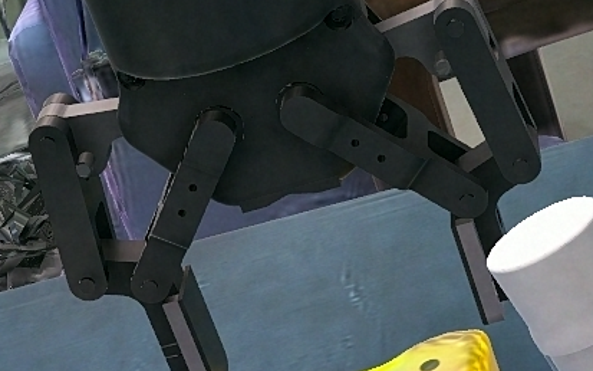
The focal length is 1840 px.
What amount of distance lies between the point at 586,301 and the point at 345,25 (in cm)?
24.5

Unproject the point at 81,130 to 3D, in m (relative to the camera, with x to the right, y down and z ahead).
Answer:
(-0.064, -0.016, 0.549)

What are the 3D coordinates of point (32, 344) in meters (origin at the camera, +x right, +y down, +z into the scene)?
(-0.115, 0.069, 0.808)

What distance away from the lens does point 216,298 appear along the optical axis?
0.79 m

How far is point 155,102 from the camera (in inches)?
21.11

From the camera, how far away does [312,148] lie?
540 millimetres

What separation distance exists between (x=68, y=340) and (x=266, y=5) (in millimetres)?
337

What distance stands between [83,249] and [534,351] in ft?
0.63

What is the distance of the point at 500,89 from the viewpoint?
527 millimetres

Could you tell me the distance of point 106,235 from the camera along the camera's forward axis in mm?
578

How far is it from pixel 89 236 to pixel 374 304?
0.679 ft

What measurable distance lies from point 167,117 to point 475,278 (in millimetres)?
105

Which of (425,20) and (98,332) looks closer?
(425,20)

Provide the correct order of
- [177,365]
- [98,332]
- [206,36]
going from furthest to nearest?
[98,332] → [177,365] → [206,36]

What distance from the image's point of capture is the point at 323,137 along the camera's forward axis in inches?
20.82

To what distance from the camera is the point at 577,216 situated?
295 millimetres

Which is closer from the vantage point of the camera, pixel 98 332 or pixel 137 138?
pixel 137 138

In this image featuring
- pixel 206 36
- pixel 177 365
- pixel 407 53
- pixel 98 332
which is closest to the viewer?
pixel 206 36

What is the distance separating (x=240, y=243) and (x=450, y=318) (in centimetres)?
14.8

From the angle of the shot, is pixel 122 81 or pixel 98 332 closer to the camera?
pixel 122 81

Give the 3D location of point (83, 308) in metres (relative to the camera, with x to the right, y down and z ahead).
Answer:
(-0.094, 0.055, 0.822)

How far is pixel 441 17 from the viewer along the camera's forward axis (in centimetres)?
51.8

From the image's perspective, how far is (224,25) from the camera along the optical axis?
49.6 cm
